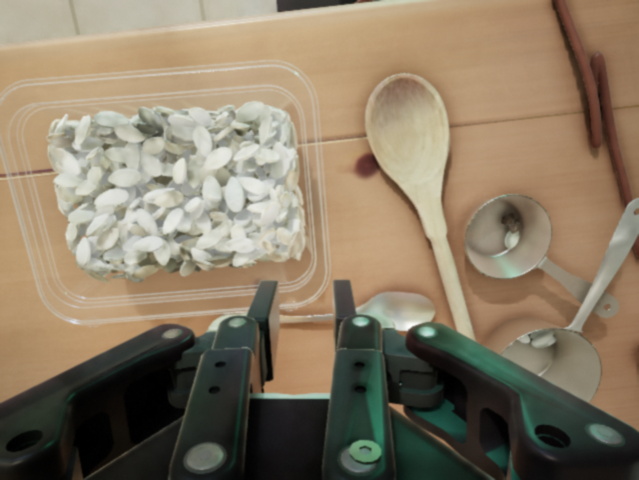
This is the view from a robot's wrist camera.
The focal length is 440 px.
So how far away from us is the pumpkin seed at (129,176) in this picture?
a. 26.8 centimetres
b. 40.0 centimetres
a
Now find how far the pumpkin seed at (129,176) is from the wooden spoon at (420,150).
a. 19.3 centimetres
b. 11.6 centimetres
a
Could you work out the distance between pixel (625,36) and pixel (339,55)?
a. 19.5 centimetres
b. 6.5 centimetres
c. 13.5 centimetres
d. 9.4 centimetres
a
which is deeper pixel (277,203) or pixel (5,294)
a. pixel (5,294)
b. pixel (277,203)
a
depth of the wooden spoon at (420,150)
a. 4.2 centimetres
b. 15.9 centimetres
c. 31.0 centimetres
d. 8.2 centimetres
c
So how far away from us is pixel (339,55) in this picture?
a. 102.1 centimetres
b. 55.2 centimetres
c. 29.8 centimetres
c
